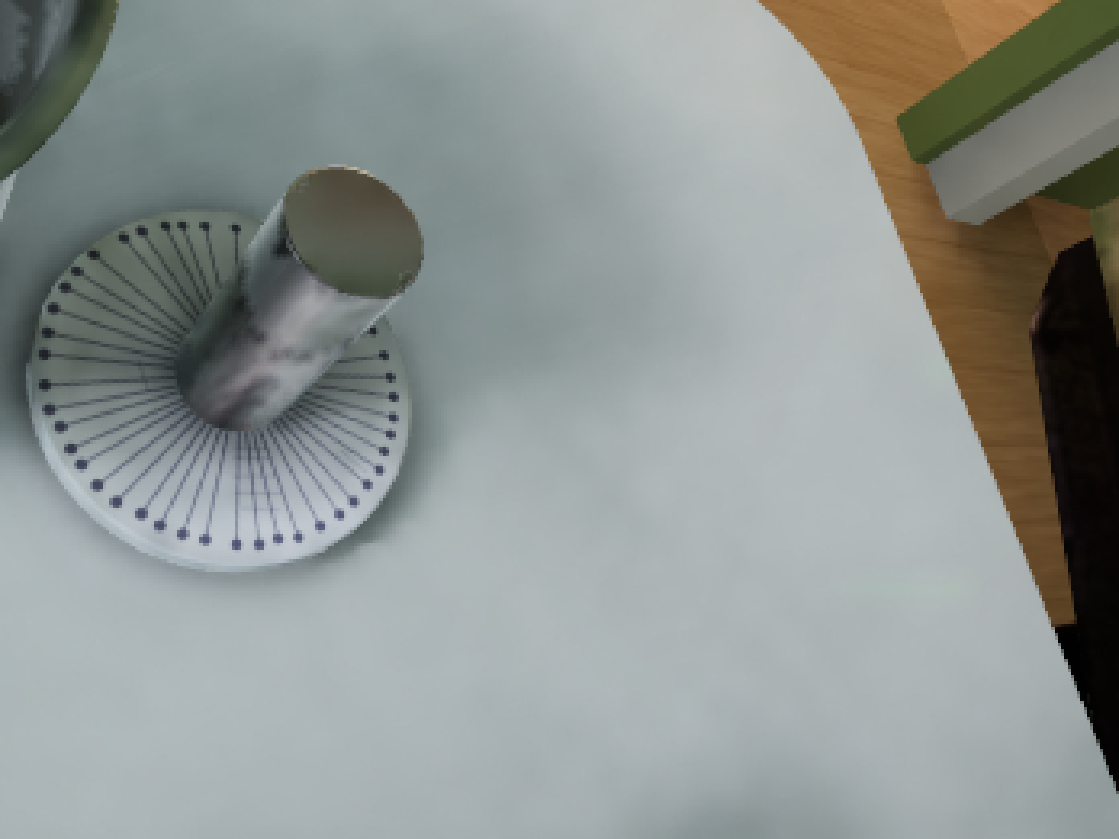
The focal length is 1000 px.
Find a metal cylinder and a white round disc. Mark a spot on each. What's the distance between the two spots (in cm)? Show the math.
Metal cylinder: pixel (326, 287), depth ≈ 20.1 cm
White round disc: pixel (75, 361), depth ≈ 24.9 cm
Offset in the image plane ≈ 7.3 cm
Depth offset = 24.9 - 20.1 = 4.8 cm
Distance = √(offset in the image plane² + depth offset²) = √(7.3² + 4.8²) = 8.7 cm
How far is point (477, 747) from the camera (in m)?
0.271
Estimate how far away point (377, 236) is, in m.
0.212
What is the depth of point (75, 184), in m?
0.279
